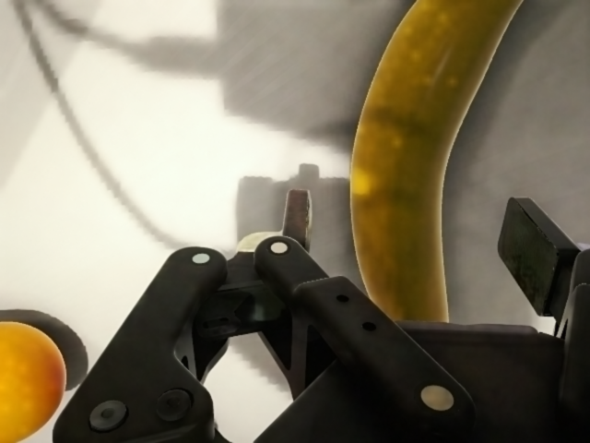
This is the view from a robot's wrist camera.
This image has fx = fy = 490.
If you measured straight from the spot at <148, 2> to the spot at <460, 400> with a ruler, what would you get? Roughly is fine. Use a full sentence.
In the real scene, the spot at <148, 2> and the spot at <460, 400> are separated by 7 inches, point to point.
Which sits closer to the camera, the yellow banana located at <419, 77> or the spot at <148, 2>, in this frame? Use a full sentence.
The nearer to the camera, of the yellow banana located at <419, 77> and the spot at <148, 2>, is the yellow banana located at <419, 77>.
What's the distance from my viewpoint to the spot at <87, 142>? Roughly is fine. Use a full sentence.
From the viewpoint of this photo, the spot at <87, 142> is 8 inches away.
